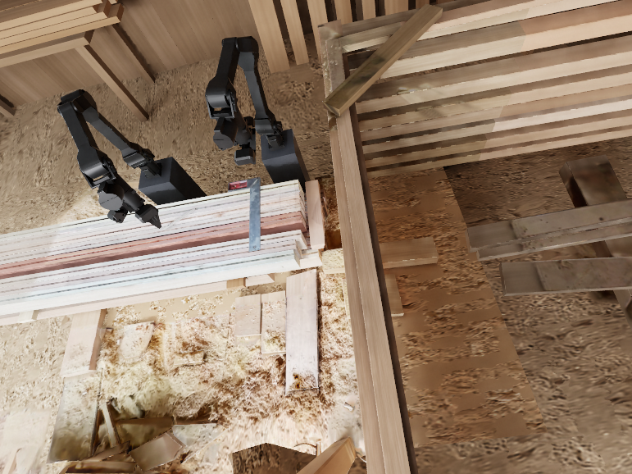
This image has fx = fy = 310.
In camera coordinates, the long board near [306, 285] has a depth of 1209mm.
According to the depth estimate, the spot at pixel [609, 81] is 886mm from the camera.
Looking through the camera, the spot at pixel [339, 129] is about 670mm away.
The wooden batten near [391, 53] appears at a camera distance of 721mm.
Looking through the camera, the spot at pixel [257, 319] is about 1194mm away.
